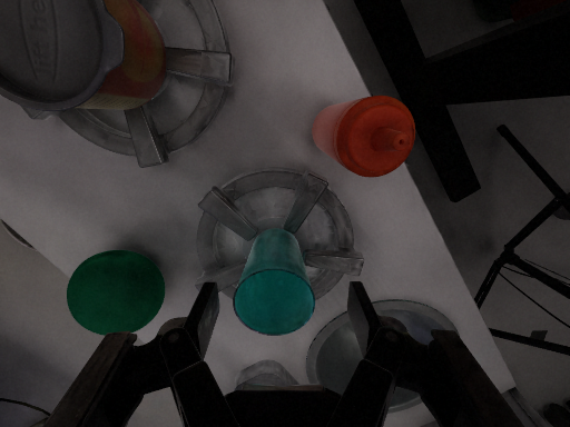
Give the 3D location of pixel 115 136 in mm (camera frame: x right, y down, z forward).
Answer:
(-120, -55, 185)

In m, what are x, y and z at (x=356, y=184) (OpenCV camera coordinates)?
(0.058, -0.024, 0.212)

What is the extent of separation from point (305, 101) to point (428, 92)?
42.5 cm

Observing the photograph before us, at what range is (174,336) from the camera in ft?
0.365

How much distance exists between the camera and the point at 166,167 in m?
0.205

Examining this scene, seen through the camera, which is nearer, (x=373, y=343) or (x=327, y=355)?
(x=373, y=343)

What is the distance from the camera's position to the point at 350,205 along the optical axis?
8.59 inches

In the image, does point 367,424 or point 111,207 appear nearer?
point 367,424

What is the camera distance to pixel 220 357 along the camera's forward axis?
277mm

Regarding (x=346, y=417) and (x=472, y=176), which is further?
(x=472, y=176)

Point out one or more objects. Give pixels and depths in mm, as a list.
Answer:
- red ketchup bottle (325, 131): 140 mm
- teal cup (284, 287): 200 mm
- green ball (106, 298): 177 mm

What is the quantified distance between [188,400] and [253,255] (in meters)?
0.099

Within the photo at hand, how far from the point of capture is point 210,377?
0.090 metres

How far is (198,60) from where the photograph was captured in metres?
0.157

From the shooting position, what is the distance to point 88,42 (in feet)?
0.365

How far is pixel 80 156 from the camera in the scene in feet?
0.657

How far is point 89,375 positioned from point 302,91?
19.1cm

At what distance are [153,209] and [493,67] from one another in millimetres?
429
